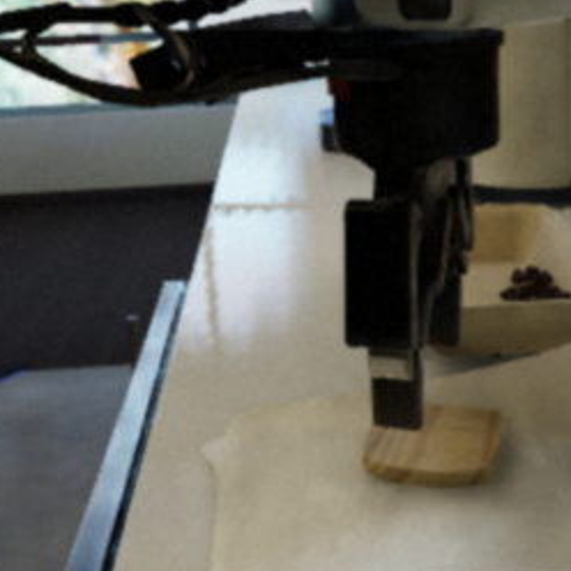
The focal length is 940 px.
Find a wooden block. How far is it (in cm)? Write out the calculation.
Location: (452, 445)
Edge pixels: (366, 439), (501, 452)
Span in the image = sqrt((501 - 366)^2 + (452 - 439)^2) = 136 px
Actual span: about 6.4 cm
Distance = focal length * actual span / span in the image = 940 * 6.4 / 136 = 44.2 cm
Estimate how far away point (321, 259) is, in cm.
79.0
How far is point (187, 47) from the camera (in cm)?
34.1
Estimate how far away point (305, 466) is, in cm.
45.2
